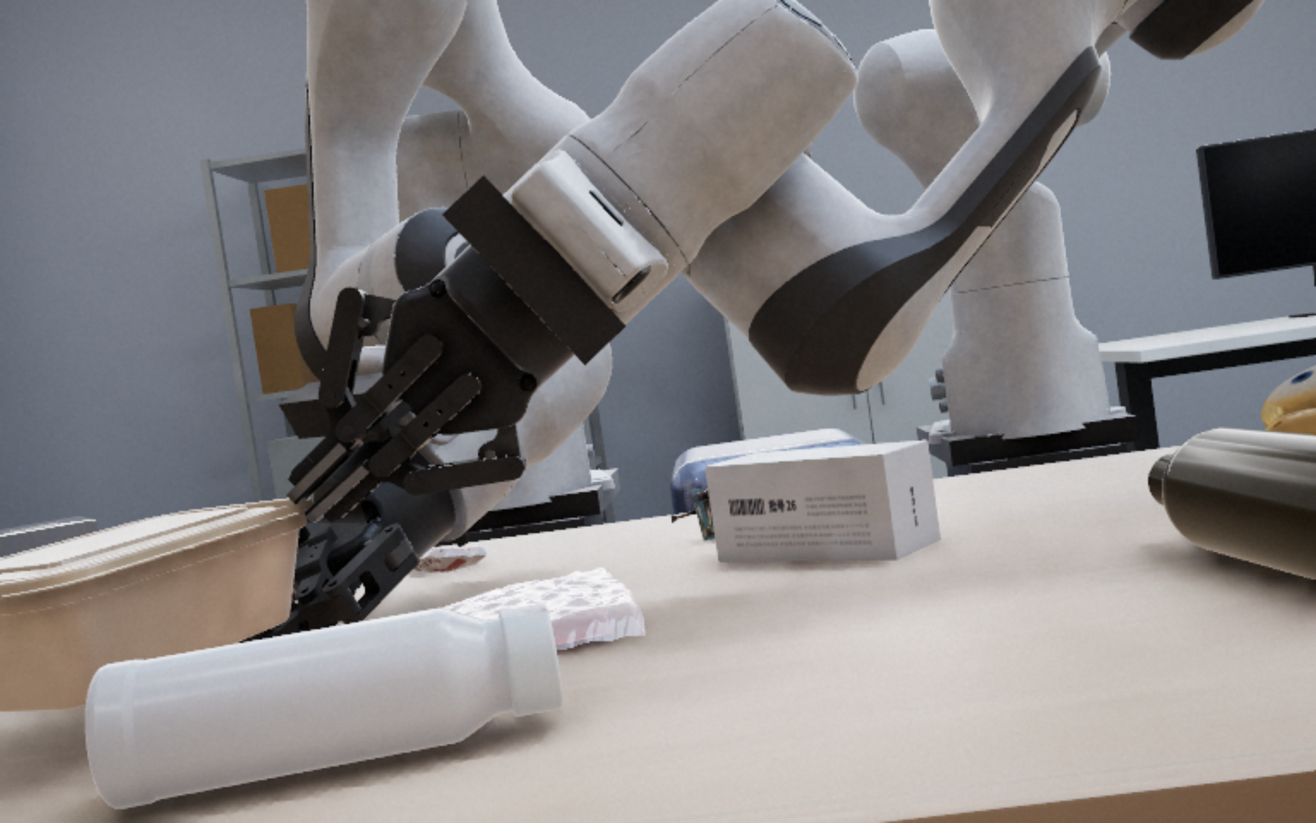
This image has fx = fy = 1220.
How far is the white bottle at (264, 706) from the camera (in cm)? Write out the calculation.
Physical size ≈ 14.8 cm
Endpoints: (85, 742), (505, 659)
Size in the image = √((505 − 85)² + (742 − 659)²) = 428 px
Depth = focal length × physical size ÷ size in the image = 1220 × 14.8 ÷ 428 = 42.2 cm
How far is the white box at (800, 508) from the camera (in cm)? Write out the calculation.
Physical size ≈ 14.1 cm
Endpoints: (711, 515), (935, 498)
Size in the image = √((935 − 711)² + (515 − 498)²) = 225 px
Depth = focal length × physical size ÷ size in the image = 1220 × 14.1 ÷ 225 = 76.5 cm
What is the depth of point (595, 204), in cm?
54.2
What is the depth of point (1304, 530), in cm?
49.0
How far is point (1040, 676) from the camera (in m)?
0.449
